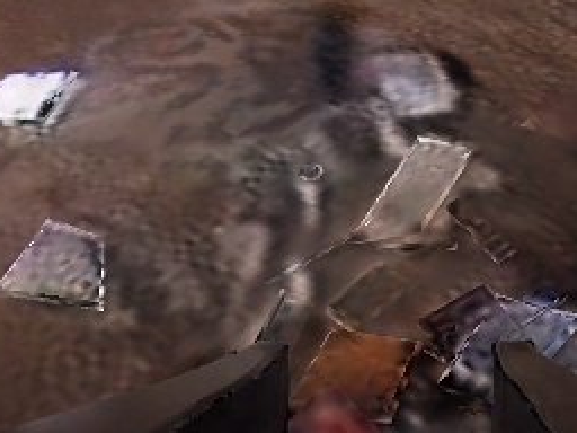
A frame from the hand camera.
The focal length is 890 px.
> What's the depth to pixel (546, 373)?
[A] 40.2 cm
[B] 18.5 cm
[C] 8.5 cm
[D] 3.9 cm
C
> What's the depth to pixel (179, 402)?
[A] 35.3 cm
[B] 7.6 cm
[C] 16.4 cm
B
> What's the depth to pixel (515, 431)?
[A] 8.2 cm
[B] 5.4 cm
A
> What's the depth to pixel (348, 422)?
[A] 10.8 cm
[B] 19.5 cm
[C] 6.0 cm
A
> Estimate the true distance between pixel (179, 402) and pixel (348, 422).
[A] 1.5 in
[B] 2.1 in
A
